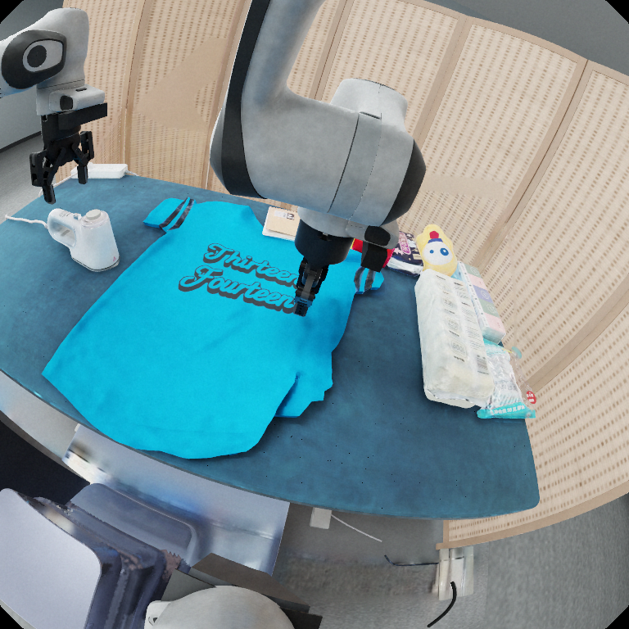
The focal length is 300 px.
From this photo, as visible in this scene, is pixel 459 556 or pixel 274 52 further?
pixel 459 556

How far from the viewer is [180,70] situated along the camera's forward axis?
918 millimetres

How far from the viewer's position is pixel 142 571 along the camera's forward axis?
230mm

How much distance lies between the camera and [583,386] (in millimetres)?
593

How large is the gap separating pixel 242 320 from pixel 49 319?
0.35 m

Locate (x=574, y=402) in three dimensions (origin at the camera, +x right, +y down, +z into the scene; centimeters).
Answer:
(77.3, 26.2, 60.9)

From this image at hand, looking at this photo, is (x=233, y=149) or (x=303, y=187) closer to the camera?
(x=233, y=149)

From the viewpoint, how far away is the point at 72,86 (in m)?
0.24

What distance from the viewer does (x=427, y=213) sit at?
1.15m

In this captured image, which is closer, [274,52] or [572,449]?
[274,52]

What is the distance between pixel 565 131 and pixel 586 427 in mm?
919

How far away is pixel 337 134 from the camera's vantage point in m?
0.18

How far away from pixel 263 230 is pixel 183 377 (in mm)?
412

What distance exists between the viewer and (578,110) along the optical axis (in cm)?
50.8

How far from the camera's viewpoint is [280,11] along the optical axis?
96 millimetres

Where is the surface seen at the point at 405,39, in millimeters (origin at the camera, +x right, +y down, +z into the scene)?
(369, -1120, 792)

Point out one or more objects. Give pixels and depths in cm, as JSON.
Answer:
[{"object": "shirt", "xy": [192, 324], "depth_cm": 44.3}, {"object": "white steamer", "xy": [70, 227], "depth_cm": 42.0}, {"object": "white power strip", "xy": [121, 170], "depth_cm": 72.2}, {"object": "white tissue pack", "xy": [450, 378], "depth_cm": 41.1}]

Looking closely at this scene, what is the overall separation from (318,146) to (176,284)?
1.321 ft
